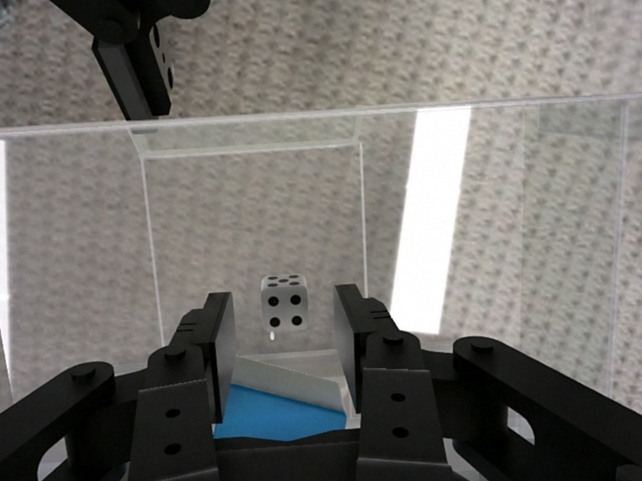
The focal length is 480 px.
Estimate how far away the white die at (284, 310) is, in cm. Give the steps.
Actual span: about 1.9 cm
Edges: (282, 275), (286, 331)
Span in pixels = sqrt((286 - 282)^2 + (331 - 275)^2) = 56 px
Depth = focal length * actual span / span in pixels = 480 * 1.9 / 56 = 16.3 cm
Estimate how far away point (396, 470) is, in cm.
6.1
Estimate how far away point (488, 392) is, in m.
0.097
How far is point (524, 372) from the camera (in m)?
0.095
